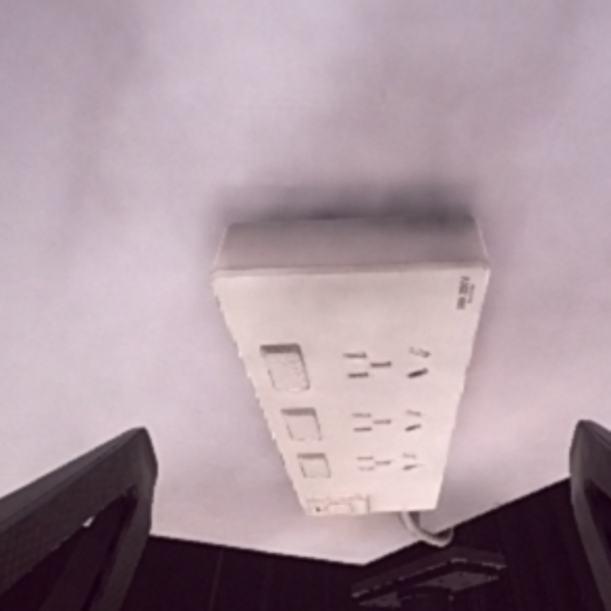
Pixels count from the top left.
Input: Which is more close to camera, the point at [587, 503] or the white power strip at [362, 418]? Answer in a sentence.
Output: From the camera's viewpoint, the closer of the point at [587, 503] and the white power strip at [362, 418] is the point at [587, 503].
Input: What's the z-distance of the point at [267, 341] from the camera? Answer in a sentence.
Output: Measured from the camera, the point at [267, 341] is 15.2 centimeters away.
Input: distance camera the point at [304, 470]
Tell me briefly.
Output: The depth at the point at [304, 470] is 23.1 centimeters.
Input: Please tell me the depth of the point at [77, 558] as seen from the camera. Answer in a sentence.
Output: The camera is separated from the point at [77, 558] by 9.2 centimeters.
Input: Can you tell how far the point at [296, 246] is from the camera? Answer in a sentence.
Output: The range from the camera to the point at [296, 246] is 13.4 centimeters.
